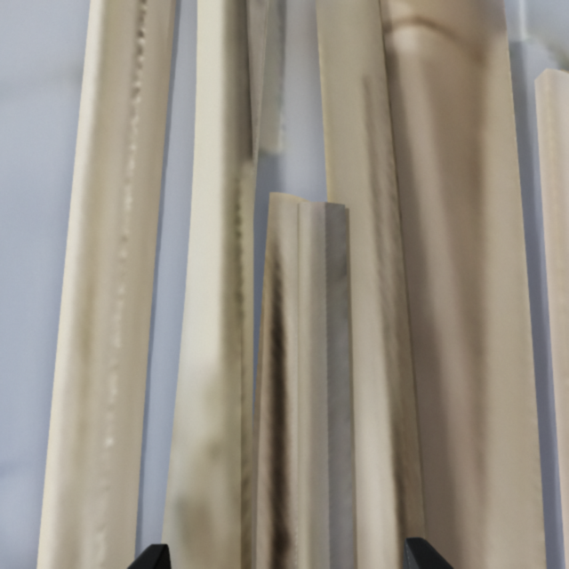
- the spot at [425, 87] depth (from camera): 0.153 metres.
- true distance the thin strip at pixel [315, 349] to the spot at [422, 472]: 0.032 metres.
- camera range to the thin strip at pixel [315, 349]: 0.125 metres.
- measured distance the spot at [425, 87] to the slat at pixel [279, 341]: 0.074 metres.
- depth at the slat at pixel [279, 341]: 0.131 metres.
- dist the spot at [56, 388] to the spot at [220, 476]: 0.038 metres.
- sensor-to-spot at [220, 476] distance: 0.120 metres.
